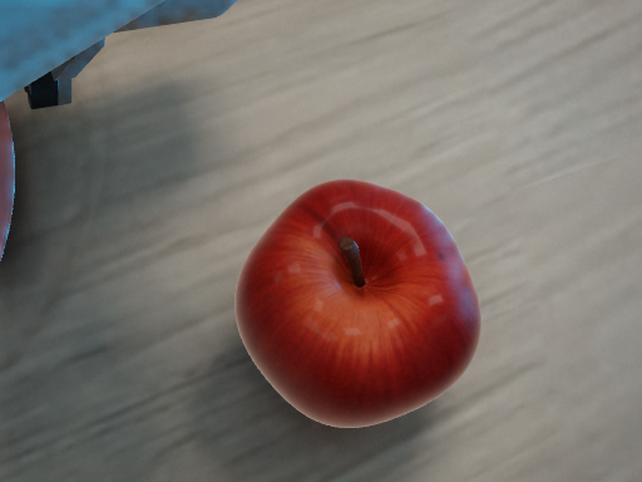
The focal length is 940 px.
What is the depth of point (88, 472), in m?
0.306
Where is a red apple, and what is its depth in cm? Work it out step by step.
Position in the image: (347, 316)
Endpoints: (274, 220), (445, 391)
Size in the image = √((445 − 274)² + (391 − 220)²) = 242 px
Physical size ≈ 7.0 cm
Depth = focal length × physical size ÷ size in the image = 940 × 7.0 ÷ 242 = 27.2 cm
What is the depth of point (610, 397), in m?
0.335
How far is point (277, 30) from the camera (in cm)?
39.3
